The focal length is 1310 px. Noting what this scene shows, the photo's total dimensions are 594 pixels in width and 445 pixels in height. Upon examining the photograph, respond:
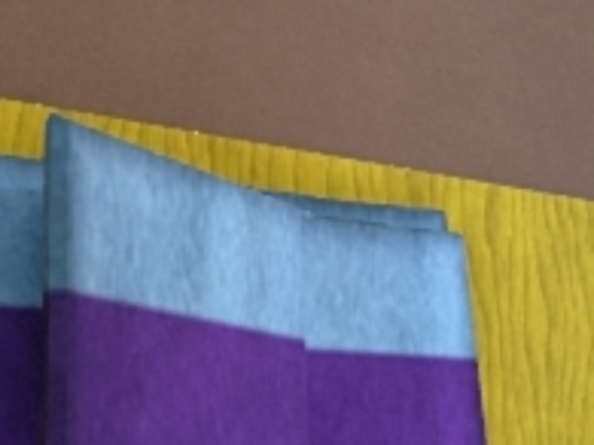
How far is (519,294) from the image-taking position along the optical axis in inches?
10.72

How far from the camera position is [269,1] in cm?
34.6

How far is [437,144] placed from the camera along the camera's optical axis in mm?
376

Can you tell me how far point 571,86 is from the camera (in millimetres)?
419

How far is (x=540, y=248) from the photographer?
0.916 ft

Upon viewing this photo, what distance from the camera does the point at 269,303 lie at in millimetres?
214

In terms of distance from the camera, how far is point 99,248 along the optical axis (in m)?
0.17

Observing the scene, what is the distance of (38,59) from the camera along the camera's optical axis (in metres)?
0.30

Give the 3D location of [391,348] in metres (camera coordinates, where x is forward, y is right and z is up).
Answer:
(0.235, 0.016, -0.022)

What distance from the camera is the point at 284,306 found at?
0.22m
